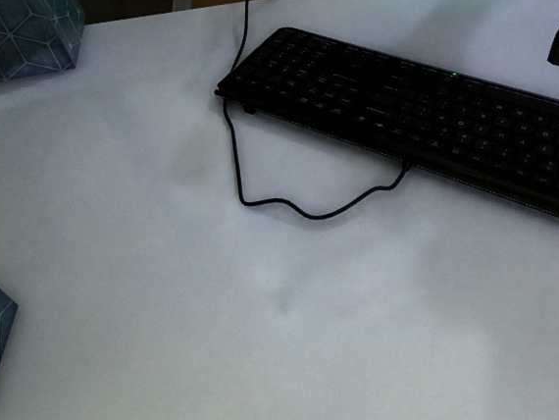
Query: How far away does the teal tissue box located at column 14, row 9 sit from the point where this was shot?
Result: Roughly 642 mm.
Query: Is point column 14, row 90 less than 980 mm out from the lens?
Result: Yes.
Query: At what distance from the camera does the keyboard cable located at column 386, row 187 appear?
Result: Roughly 521 mm.
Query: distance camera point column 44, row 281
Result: Roughly 534 mm.
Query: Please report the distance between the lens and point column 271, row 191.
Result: Roughly 559 mm.
